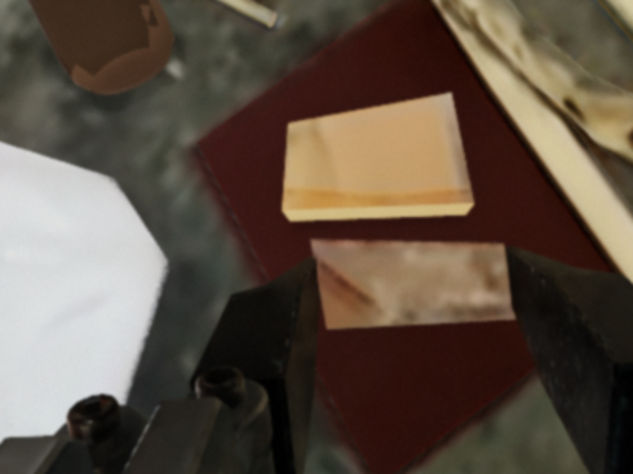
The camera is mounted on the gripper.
- Am I right that the gnarled spotted stick at [629, 123] is closer to the camera than the short wood stick at [237, 3], or not? Yes or no?
= Yes.
- Checking: how far is the pale tan wood block at [418, 143] from my camera right now in meters? Number only.
= 0.160
- The short wood stick at [237, 3] to the gnarled spotted stick at [629, 123], how far in meters? Number only.
= 0.123
- Looking at this photo, what's the depth of point [345, 80] in meters? Number only.
= 0.184
- Give me the range from the camera to point [467, 19]. Give it in meters. Number only.
= 0.167
- What is the direct line distance between point [105, 226] and the pale tan wood block at [418, 143] in meters? Number only.
= 0.098
- Estimate the camera's range to point [381, 237]. Give it in meters. Number only.
= 0.175
